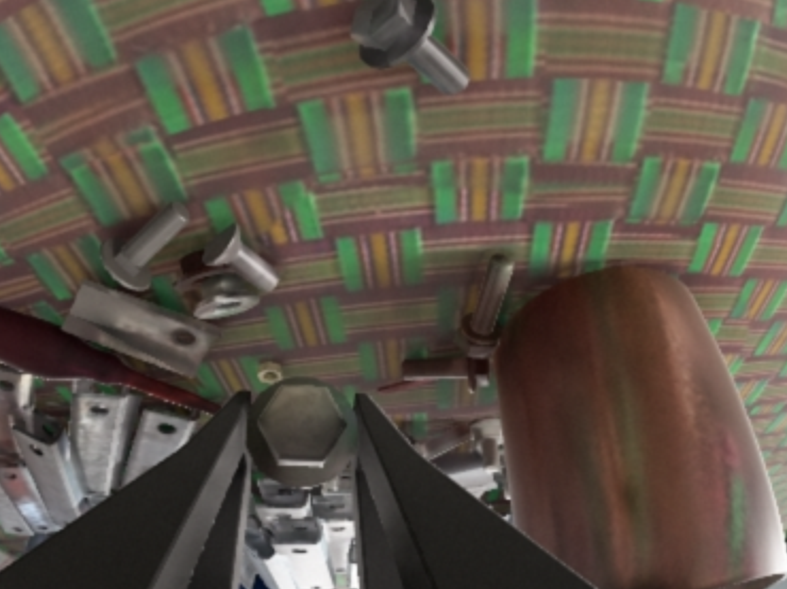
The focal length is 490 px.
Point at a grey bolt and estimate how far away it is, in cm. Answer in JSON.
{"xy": [262, 275], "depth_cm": 18.5}
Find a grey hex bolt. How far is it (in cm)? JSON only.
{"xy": [317, 447], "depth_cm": 9.6}
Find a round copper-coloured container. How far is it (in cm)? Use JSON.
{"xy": [594, 392], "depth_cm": 15.5}
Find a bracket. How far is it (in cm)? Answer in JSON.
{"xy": [311, 553], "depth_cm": 29.9}
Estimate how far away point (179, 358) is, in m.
0.230
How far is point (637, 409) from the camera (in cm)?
14.1
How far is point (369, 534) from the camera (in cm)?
9.8
